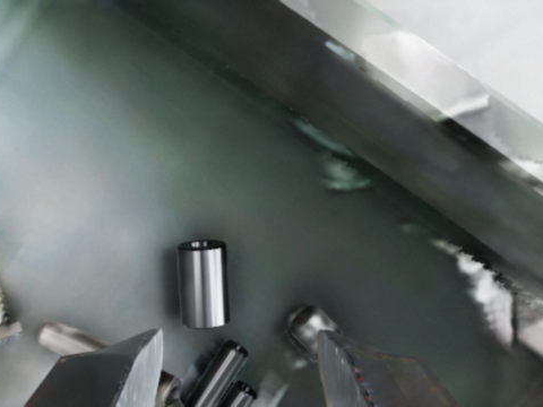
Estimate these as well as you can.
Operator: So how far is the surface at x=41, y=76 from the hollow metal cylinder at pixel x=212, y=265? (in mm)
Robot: 80 mm
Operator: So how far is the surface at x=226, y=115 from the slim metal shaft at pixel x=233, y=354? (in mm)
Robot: 76 mm
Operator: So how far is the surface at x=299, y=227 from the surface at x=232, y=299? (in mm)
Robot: 32 mm
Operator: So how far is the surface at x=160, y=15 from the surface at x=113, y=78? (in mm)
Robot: 25 mm
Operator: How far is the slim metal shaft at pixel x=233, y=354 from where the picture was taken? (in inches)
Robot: 8.0 in
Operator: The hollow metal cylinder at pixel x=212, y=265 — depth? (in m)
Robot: 0.193 m
